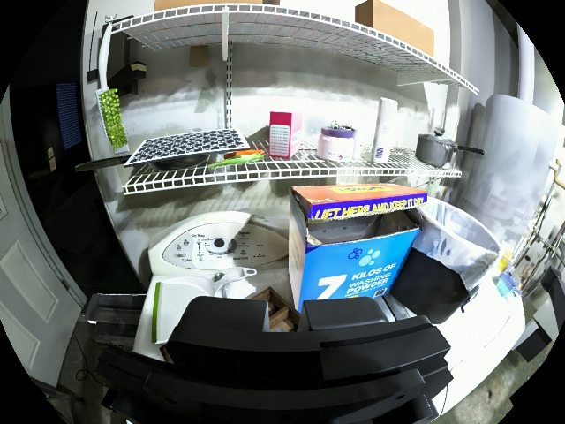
Work out how much farther the detergent box @ (385,217) lies from the camera than the bin @ (449,279) does.
Answer:
18.6 cm
How far back from the lens is the large white bottle @ (381,155)?
Answer:
56.8 cm
what depth is the black white patterned board @ (151,151) at
Answer:
43.1 cm
depth of the green brush @ (109,118)
Answer:
28.8 cm
depth of the gray pot @ (441,160)
Answer:
62.4 cm
Under 30 cm from the camera, the spot at (98,155)? Answer yes or no.
Answer:
no
